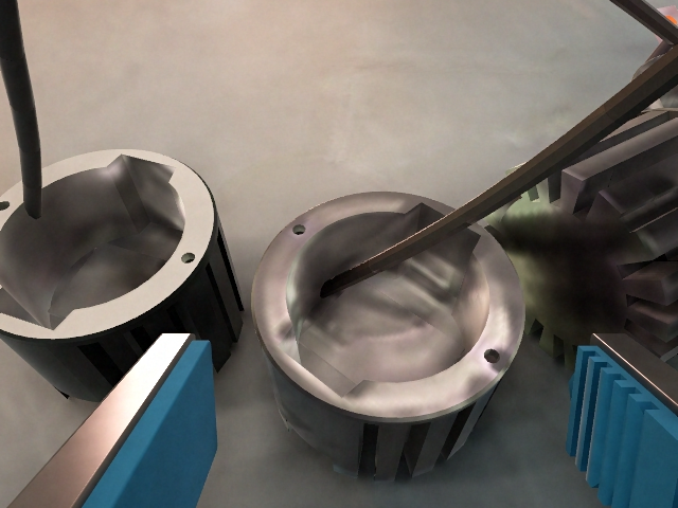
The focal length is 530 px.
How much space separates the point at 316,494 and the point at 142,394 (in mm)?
56

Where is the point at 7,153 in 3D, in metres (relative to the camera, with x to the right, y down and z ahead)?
(-0.112, -0.034, 0.178)

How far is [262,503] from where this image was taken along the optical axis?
0.110 metres

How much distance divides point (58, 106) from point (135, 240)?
9.2 centimetres

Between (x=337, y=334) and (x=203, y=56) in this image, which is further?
(x=203, y=56)

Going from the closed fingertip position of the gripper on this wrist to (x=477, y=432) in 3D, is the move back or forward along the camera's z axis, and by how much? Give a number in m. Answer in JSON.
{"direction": "forward", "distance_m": 0.026}

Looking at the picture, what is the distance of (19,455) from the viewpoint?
0.384 feet

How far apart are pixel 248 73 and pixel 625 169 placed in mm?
147

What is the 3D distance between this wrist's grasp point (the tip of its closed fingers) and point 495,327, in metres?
0.022

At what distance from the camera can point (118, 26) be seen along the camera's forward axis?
226 millimetres

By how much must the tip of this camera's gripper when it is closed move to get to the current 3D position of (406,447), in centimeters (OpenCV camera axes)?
(0.5, 1.6, 1.9)

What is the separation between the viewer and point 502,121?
18.4 centimetres

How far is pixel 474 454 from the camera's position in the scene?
4.56 inches

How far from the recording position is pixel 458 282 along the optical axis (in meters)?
0.120

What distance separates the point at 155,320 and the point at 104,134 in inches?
4.37

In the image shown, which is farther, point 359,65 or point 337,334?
point 359,65

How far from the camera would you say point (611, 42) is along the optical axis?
213mm

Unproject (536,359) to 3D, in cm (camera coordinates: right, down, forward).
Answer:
(4.9, 2.6, 12.9)

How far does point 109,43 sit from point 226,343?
0.158 meters

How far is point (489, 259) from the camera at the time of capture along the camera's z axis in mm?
102

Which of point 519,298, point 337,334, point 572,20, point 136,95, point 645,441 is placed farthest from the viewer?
point 572,20

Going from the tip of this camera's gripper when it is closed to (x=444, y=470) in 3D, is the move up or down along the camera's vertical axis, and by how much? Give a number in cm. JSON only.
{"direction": "down", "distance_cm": 2.2}

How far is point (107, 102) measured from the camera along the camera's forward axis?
0.194 metres

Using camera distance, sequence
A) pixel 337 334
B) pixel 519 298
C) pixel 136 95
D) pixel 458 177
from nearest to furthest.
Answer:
1. pixel 519 298
2. pixel 337 334
3. pixel 458 177
4. pixel 136 95

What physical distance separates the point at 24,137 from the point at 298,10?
17.1 centimetres

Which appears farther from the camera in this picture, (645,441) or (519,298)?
(519,298)

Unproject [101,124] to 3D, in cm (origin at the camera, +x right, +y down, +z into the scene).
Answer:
(-8.4, -4.6, 18.6)
